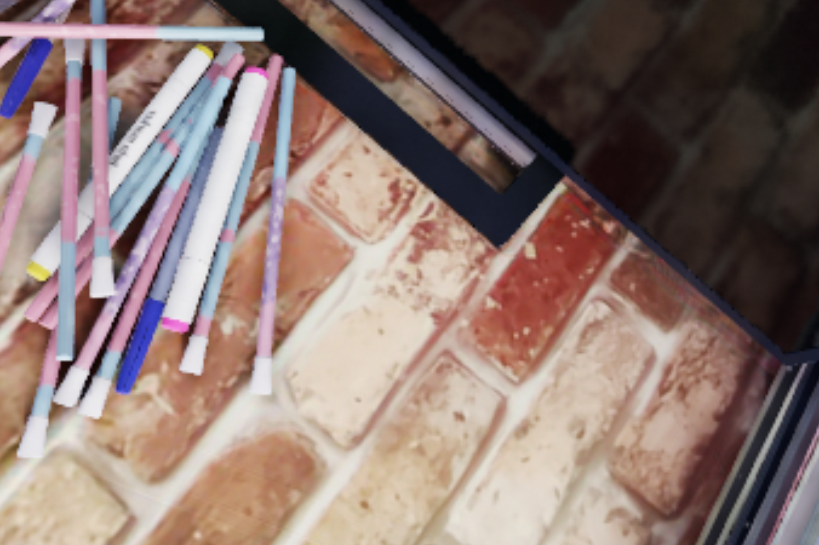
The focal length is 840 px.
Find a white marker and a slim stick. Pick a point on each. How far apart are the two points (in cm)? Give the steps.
White marker: pixel (180, 306), depth ≈ 42.2 cm
Slim stick: pixel (260, 379), depth ≈ 43.0 cm
Difference across the image ≈ 5.4 cm
Depth difference = 43.0 − 42.2 = 0.8 cm
Total distance = √(difference across the image² + depth difference²) = √(5.4² + 0.8²) = 5.5 cm
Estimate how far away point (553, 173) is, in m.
0.49
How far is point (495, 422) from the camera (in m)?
0.47
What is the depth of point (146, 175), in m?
0.44
